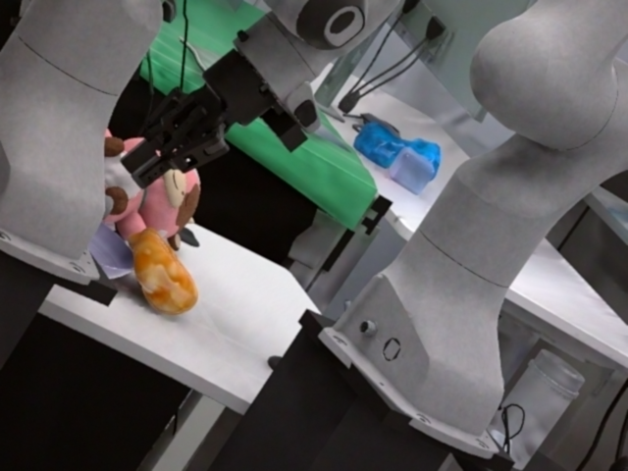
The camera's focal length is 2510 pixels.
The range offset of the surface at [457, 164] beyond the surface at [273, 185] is 0.95 m.
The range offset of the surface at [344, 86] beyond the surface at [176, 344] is 1.90 m.
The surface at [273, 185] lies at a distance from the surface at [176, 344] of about 0.92 m.
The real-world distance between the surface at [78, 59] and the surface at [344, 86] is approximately 2.35 m.
